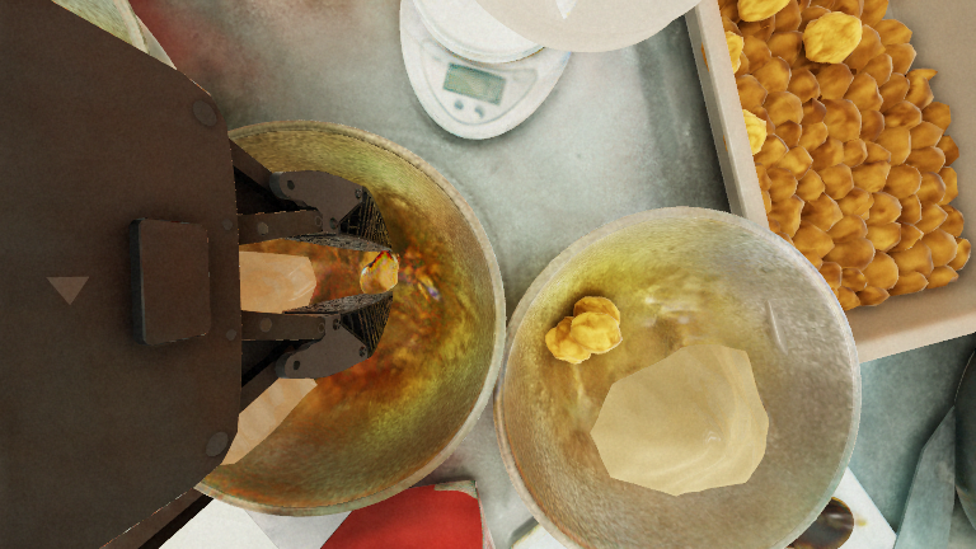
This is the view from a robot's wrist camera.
The gripper-frame move from the fingertips to the large knife seen at (938, 455) is 40.1 cm right, 14.2 cm down and 9.6 cm forward.
